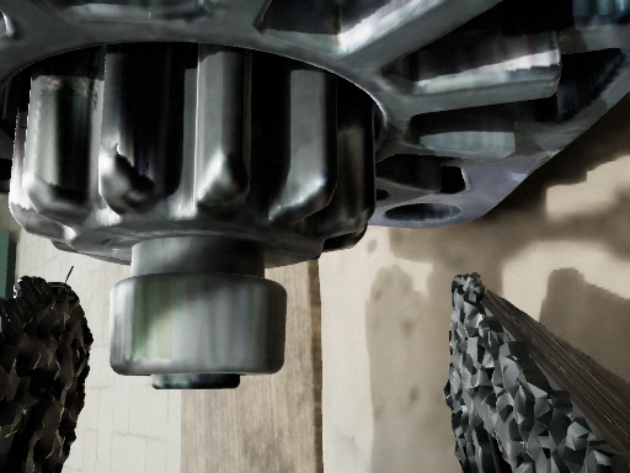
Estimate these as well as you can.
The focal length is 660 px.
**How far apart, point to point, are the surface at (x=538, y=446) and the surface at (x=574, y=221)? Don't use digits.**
Eighty-one millimetres.

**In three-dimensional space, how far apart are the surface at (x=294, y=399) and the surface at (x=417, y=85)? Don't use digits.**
Five hundred twenty-seven millimetres.

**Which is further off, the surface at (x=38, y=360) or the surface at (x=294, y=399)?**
The surface at (x=294, y=399).

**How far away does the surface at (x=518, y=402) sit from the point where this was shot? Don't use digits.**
Sixty-six millimetres.

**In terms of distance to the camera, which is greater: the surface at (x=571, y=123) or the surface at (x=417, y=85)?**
The surface at (x=571, y=123).

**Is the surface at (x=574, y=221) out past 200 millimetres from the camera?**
No.

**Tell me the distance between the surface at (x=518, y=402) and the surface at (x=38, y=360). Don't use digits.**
Fifty-eight millimetres.

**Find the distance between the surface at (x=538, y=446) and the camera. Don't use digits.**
Sixty-one millimetres.

